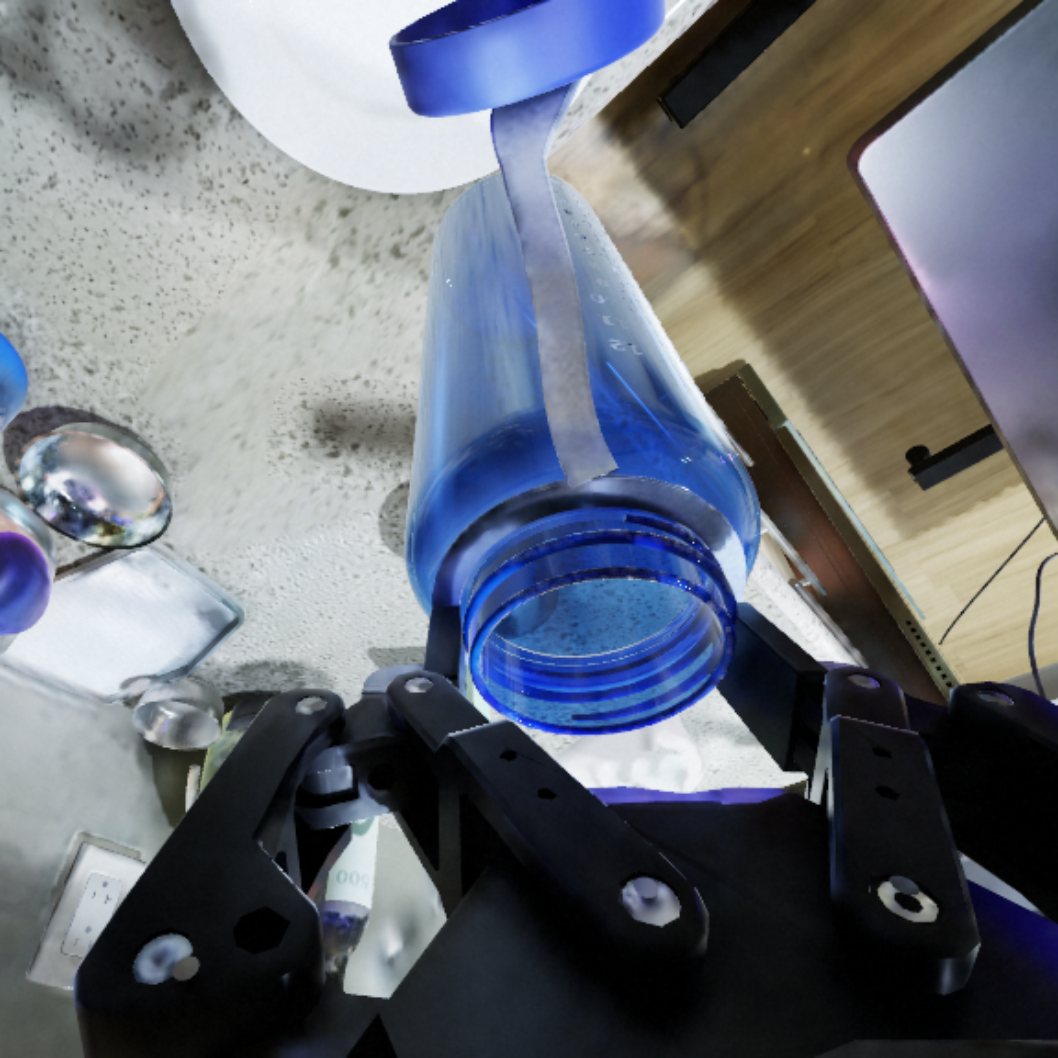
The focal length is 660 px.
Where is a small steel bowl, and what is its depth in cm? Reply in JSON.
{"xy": [59, 476], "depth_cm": 52.2}
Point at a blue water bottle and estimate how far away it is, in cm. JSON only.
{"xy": [577, 485], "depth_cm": 13.9}
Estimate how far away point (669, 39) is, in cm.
33.9
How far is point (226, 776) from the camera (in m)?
0.09
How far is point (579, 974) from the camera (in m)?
0.07
